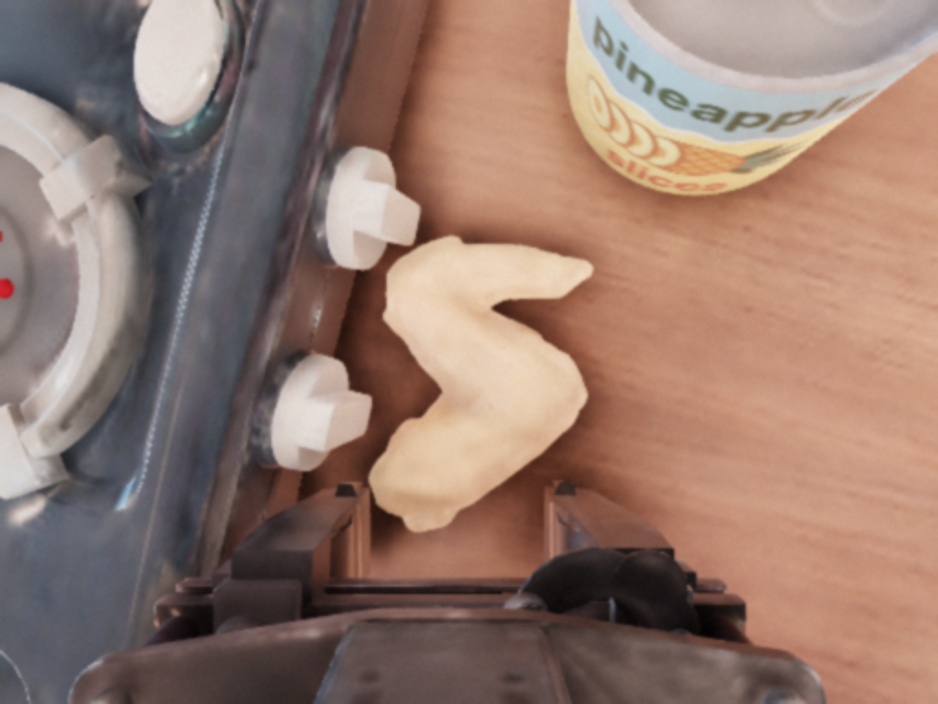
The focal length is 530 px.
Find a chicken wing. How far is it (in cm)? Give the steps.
Position in the image: (464, 437)
Endpoints: (472, 503), (495, 244)
Size in the image = sqrt((495 - 472)**2 + (503 - 244)**2) = 260 px
Actual size ~ 6.0 cm
Distance = focal length * actual size / size in the image = 530 * 6.0 / 260 = 12.2 cm
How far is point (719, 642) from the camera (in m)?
0.074
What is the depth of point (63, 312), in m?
0.106
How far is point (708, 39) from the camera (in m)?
0.085
